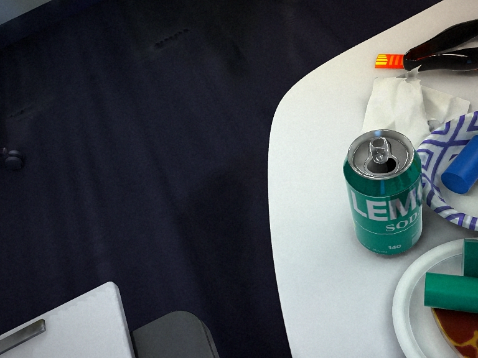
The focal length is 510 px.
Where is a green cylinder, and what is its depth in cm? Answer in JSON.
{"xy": [461, 298], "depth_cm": 41.9}
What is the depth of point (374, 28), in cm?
188.1
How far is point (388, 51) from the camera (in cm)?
68.0
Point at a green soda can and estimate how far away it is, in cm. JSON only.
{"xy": [388, 194], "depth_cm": 42.0}
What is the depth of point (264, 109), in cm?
177.7
